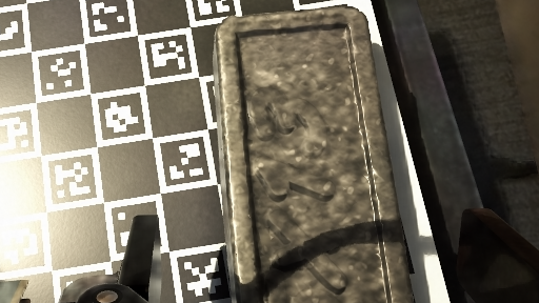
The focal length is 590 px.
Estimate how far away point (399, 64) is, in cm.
26.6
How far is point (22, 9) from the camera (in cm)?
22.5
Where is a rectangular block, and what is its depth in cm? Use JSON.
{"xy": [340, 196], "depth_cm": 17.7}
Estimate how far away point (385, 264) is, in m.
0.17
